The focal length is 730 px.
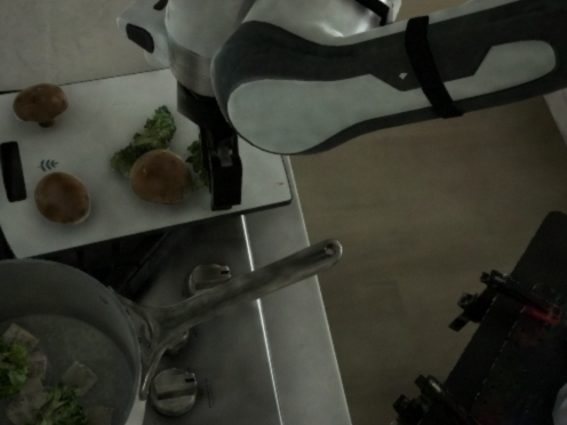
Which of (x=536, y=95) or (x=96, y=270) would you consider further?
(x=96, y=270)

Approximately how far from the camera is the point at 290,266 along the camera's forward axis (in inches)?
24.57

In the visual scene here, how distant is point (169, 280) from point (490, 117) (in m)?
1.658

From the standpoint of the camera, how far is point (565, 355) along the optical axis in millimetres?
994

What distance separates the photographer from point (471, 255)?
1943mm

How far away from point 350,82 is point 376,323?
143.0 cm

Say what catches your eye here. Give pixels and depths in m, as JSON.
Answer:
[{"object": "hob grate", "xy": [133, 285], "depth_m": 0.759}, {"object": "stove knob", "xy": [176, 400], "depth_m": 0.685}, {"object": "broccoli floret", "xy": [161, 122], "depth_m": 0.798}, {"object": "brown mushroom", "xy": [165, 182], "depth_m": 0.741}]

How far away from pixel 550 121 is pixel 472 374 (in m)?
1.455

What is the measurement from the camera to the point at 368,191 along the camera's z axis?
202.1cm

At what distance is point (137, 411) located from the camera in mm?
591

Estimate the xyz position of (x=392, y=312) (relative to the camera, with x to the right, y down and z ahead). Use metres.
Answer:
(0.275, 0.252, 1.833)

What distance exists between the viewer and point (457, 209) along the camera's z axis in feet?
6.617

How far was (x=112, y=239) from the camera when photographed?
0.750 m

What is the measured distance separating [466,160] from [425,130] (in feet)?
0.496

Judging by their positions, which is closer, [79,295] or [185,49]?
[185,49]

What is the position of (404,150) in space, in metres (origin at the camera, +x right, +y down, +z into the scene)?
(0.350, -0.181, 2.109)

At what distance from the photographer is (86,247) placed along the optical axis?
0.746m
